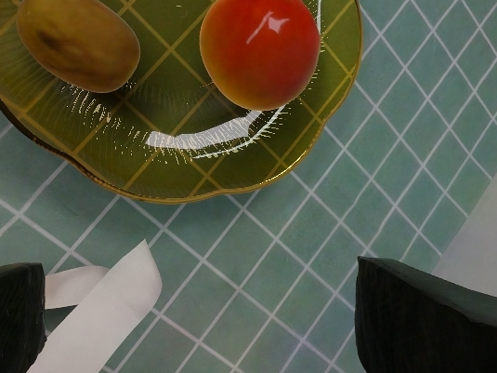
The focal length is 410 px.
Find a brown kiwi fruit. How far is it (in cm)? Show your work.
Location: (96, 44)
Opposite edges: (53, 74), (101, 1)
Span in the image = sqrt((101 - 53)^2 + (74 - 1)^2) = 87 px
Real span: about 4.7 cm
Depth = focal length * real span / span in the image = 410 * 4.7 / 87 = 22.1 cm
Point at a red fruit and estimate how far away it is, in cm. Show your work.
Location: (268, 39)
Opposite edges: (211, 78), (310, 12)
Span in the image = sqrt((310 - 211)^2 + (78 - 12)^2) = 119 px
Real span: about 6.7 cm
Depth = focal length * real span / span in the image = 410 * 6.7 / 119 = 23.1 cm
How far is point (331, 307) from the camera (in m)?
0.347
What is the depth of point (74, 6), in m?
0.206
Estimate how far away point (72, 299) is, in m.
0.232
